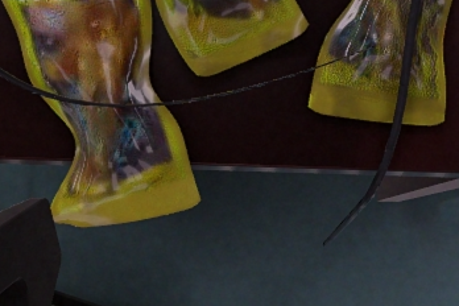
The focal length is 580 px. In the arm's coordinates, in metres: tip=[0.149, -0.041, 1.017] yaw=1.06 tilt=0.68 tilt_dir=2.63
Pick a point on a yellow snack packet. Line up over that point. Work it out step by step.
Yellow snack packet: pixel (252, 11)
Going straight down, the gripper lands at: (269, 231)
Offset right in the picture ~ -0.014 m
Offset up in the picture ~ 0.113 m
Picture right, in the arm's axes = (cos(yaw), sin(yaw)) = (cos(1.06), sin(1.06)) = (0.489, 0.872)
Picture up, in the arm's axes = (-sin(yaw), cos(yaw)) = (-0.872, 0.489)
Move = offset right * picture right + offset up * picture up = -0.014 * (0.489, 0.872) + 0.113 * (-0.872, 0.489) = (-0.105, 0.043) m
Target = tip + move = (0.149, -0.041) + (-0.105, 0.043) = (0.044, 0.002) m
Length of the move = sqrt((-0.105)**2 + 0.043**2) = 0.113 m
Lined up before moving (within 0.02 m)? 0.113 >= 0.02, so no
